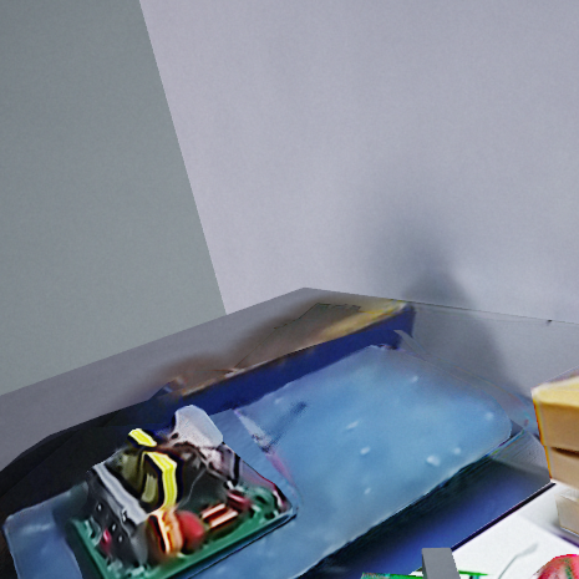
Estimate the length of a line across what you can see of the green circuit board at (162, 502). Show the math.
Physical span ≈ 17.0 cm
Endpoints: (73, 553), (240, 458)
Span in pixels = √((240 - 73)² + (553 - 458)²) = 192 px
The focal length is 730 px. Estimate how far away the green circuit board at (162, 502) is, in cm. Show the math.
Distance from the camera = focal length × physical span / span in pixels = 730 × 17.0 / 192 = 64.6 cm
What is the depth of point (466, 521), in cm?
71.0
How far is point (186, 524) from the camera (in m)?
0.625
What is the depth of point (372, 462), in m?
0.742
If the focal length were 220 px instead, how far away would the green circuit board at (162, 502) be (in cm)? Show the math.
Distance from the camera = focal length × physical span / span in pixels = 220 × 17.0 / 192 = 19.5 cm
